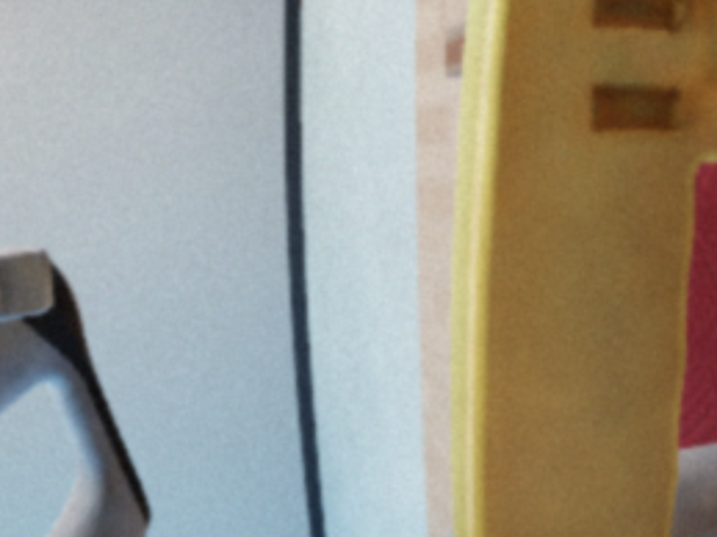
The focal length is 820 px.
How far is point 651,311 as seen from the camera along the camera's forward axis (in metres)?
0.121

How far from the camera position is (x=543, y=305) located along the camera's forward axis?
0.121m

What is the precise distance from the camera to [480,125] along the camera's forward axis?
122 mm

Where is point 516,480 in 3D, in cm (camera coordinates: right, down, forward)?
(2.5, 3.4, 12.4)

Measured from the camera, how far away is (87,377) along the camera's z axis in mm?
610

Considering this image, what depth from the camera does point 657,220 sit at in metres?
0.119

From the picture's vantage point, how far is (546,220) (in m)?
0.119

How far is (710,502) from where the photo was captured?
26.42 inches

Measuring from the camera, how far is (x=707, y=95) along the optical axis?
0.117 m

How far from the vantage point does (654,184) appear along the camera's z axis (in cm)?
11.8
